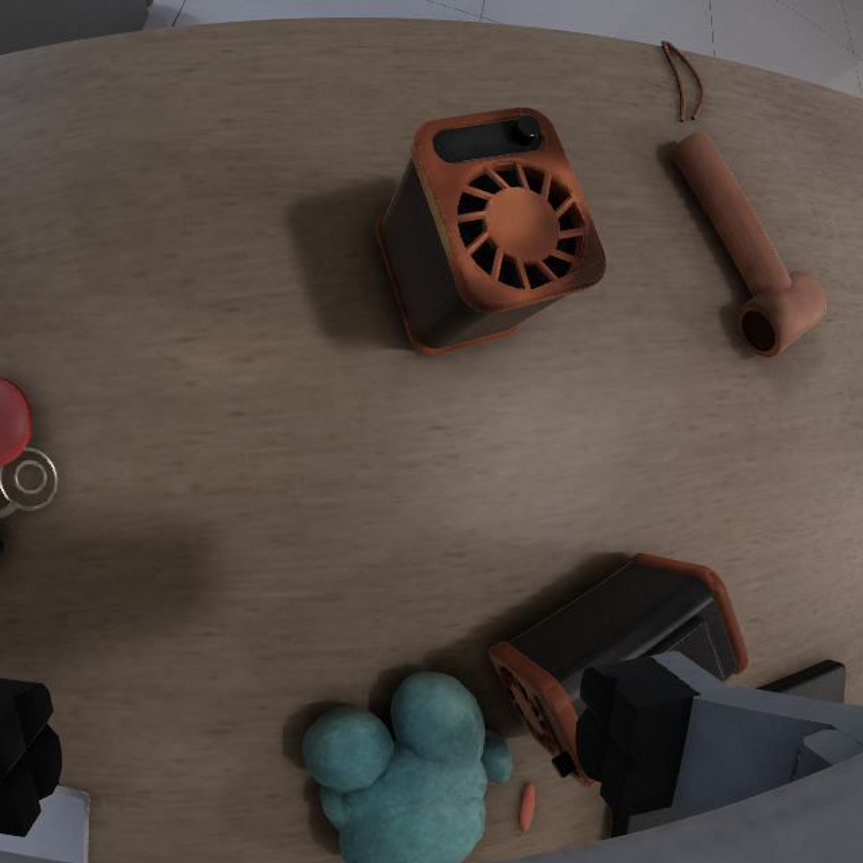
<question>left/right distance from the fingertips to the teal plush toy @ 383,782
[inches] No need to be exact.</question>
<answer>right 1 inch</answer>
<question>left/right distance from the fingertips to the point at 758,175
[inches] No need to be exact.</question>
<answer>right 11 inches</answer>
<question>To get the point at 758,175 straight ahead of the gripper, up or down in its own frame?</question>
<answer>up</answer>
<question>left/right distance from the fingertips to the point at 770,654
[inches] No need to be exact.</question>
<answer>right 11 inches</answer>
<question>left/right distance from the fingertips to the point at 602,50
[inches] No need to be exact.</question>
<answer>right 7 inches</answer>
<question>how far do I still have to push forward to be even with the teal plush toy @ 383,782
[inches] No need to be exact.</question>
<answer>about 6 inches</answer>
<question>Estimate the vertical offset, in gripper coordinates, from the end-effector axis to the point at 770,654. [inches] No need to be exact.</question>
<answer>down 4 inches</answer>
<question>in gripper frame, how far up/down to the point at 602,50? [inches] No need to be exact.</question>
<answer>up 10 inches</answer>
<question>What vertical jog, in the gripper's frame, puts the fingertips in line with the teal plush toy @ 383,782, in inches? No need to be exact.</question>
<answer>down 5 inches</answer>
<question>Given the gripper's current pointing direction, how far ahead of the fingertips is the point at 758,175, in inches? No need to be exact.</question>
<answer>about 10 inches</answer>
